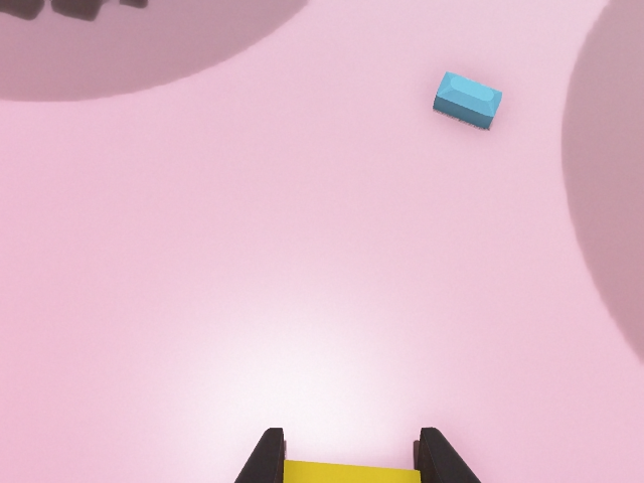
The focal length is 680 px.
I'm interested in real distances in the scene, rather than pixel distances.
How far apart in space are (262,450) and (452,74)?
0.098 meters

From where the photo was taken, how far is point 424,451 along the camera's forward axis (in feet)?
0.412

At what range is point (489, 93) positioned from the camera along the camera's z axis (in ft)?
0.531

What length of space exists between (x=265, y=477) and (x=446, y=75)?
0.339 ft

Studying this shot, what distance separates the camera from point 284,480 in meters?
0.130

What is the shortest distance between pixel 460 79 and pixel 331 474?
3.71 inches

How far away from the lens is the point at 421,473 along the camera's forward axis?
0.425ft

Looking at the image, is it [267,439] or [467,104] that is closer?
[267,439]

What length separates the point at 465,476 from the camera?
0.359ft

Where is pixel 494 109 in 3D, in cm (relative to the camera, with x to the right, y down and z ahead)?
(4.1, -3.1, 16.2)

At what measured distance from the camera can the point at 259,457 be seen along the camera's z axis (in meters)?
0.116

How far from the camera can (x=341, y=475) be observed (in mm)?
131

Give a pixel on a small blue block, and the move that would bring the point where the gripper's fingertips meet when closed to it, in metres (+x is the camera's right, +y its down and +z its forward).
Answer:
[476, 108], offset (0.031, -0.072, 0.029)

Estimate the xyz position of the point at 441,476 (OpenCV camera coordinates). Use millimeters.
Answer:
(19, 38, 110)

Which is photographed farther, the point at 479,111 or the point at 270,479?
the point at 479,111

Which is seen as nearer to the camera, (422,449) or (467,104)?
(422,449)

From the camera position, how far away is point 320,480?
0.130 meters
